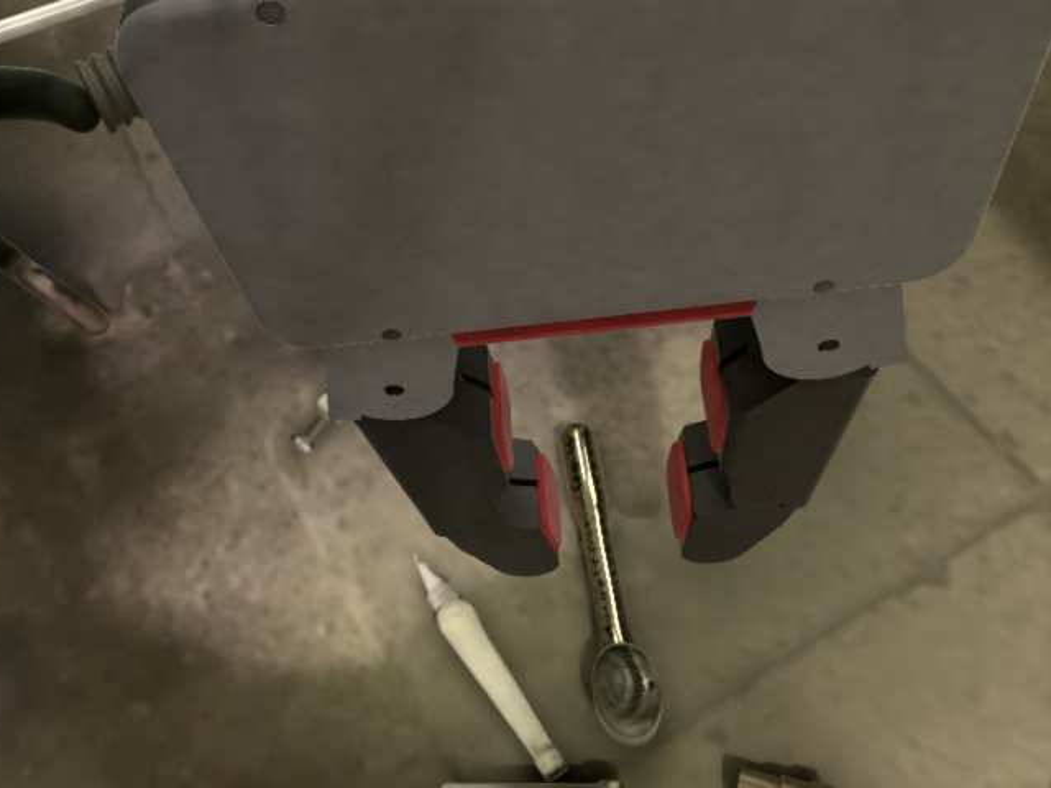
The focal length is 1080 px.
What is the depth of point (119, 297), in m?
0.666
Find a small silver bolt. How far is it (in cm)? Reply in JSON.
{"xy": [302, 439], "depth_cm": 57.0}
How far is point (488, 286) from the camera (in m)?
0.267
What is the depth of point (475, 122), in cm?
22.0
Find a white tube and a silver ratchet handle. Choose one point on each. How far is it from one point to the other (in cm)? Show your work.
White tube: pixel (480, 650), depth ≈ 49.2 cm
Silver ratchet handle: pixel (639, 714), depth ≈ 45.9 cm
Gap across the image ≈ 6.9 cm
Depth gap = 49.2 − 45.9 = 3.3 cm
Straight-line distance = √(gap across the image² + depth gap²) = √(6.9² + 3.3²) = 7.6 cm
